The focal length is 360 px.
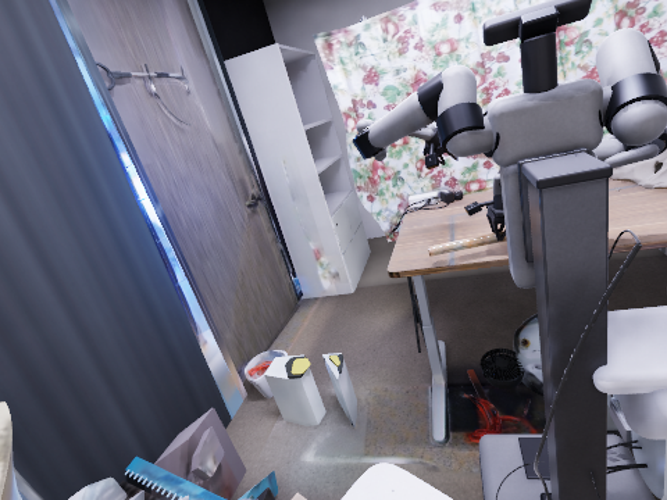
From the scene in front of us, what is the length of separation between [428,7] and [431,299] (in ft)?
5.840

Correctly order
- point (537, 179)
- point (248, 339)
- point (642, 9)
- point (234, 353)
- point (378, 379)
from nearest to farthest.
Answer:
point (537, 179) → point (642, 9) → point (378, 379) → point (234, 353) → point (248, 339)

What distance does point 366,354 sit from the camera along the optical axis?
7.277 feet

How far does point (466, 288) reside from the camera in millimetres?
2577

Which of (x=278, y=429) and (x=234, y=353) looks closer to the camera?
(x=278, y=429)

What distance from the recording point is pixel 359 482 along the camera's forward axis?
88.3 centimetres

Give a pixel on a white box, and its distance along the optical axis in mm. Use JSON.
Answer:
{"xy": [309, 404], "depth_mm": 1781}

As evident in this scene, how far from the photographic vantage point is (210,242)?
7.253 ft

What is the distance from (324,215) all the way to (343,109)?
116.8 cm

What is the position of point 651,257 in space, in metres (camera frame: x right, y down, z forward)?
(2.126, 0.051, 2.279)

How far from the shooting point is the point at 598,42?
1354 mm

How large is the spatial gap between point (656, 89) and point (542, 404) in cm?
142.5

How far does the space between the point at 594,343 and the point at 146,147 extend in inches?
78.42

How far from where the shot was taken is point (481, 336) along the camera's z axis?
2063 mm

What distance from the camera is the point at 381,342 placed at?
2.287 meters

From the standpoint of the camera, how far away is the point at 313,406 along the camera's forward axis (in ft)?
5.899

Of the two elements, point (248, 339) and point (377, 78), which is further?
point (248, 339)

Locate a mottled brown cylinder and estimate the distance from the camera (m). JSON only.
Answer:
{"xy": [482, 240], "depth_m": 1.099}

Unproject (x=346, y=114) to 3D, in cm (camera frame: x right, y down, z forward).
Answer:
(6.6, -62.8, 167.9)
